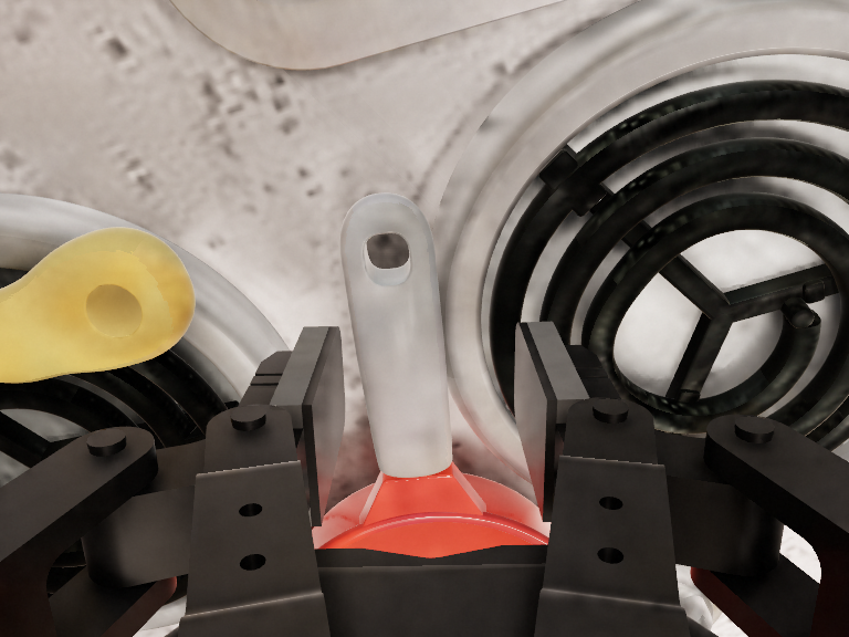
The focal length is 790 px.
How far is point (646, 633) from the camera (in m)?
0.06
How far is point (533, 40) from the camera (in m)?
0.16
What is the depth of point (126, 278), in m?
0.14
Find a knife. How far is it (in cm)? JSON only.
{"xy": [97, 277], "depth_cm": 14.3}
